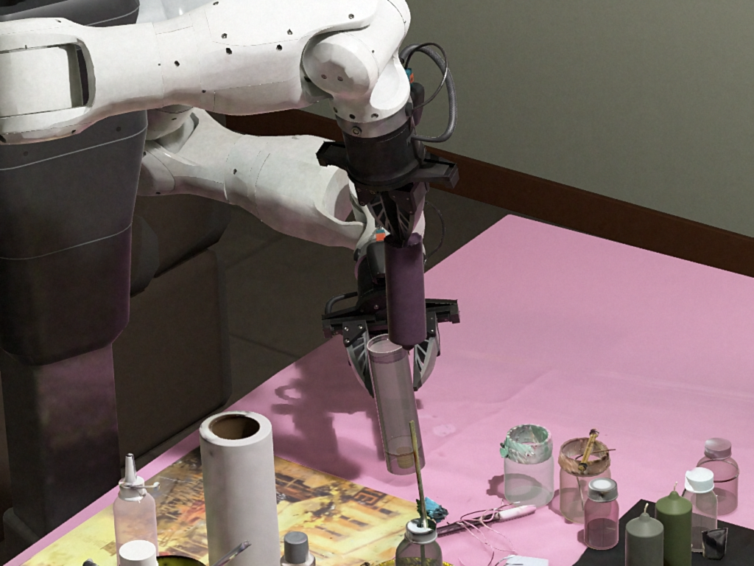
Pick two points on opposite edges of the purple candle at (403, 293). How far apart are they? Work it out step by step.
Physical span: about 3.9 cm
Opposite edges: (386, 294), (424, 293)
Span in the image = sqrt((424 - 386)^2 + (294 - 293)^2) = 38 px
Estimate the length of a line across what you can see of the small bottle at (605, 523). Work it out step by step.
Physical span: about 3.5 cm
Opposite edges: (584, 523), (618, 523)
Span in the image = 618 - 584 = 34 px
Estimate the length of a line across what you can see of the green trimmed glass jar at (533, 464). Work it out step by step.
Physical span: about 5.3 cm
Opposite edges: (503, 467), (554, 463)
Span in the image = sqrt((554 - 503)^2 + (467 - 463)^2) = 51 px
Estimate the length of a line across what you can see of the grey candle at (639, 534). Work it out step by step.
Physical span: about 3.6 cm
Opposite edges: (625, 534), (663, 534)
Span in the image = 663 - 625 = 38 px
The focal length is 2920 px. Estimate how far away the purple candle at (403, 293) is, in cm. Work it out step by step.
Depth = focal length * physical span / span in the image = 2920 * 3.9 / 38 = 299.7 cm
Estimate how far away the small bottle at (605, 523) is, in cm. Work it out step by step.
Depth = focal length * physical span / span in the image = 2920 * 3.5 / 34 = 300.6 cm
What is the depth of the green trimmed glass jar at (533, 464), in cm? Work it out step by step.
Depth = focal length * physical span / span in the image = 2920 * 5.3 / 51 = 303.5 cm
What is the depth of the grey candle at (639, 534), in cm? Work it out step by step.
Depth = focal length * physical span / span in the image = 2920 * 3.6 / 38 = 276.6 cm
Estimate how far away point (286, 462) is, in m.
3.185
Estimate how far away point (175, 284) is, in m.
4.633
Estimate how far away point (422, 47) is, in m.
2.878
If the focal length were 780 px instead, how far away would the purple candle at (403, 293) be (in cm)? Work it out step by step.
Depth = focal length * physical span / span in the image = 780 * 3.9 / 38 = 80.1 cm
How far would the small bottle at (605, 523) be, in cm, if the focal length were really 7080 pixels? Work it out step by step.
Depth = focal length * physical span / span in the image = 7080 * 3.5 / 34 = 728.8 cm
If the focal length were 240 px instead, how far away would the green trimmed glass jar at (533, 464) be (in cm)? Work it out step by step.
Depth = focal length * physical span / span in the image = 240 * 5.3 / 51 = 24.9 cm
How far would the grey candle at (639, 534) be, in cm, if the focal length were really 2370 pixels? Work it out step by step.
Depth = focal length * physical span / span in the image = 2370 * 3.6 / 38 = 224.5 cm
